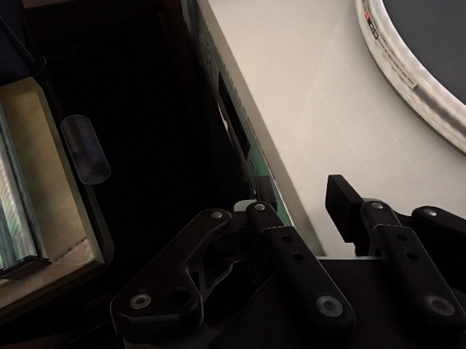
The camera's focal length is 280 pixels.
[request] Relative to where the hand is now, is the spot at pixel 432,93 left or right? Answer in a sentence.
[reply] Relative to my fingers, the spot at pixel 432,93 is on my right.
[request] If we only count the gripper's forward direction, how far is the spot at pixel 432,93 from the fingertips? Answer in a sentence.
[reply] To be level with the spot at pixel 432,93, the gripper must still advance 9.5cm.
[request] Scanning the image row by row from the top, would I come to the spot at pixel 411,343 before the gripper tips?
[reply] No.
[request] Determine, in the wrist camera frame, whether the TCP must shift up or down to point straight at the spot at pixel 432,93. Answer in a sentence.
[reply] In the wrist camera image, pointing straight at the spot at pixel 432,93 requires the gripper to move up.
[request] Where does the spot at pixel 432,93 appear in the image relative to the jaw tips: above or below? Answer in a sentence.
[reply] In the image, the spot at pixel 432,93 is above the jaw tips.
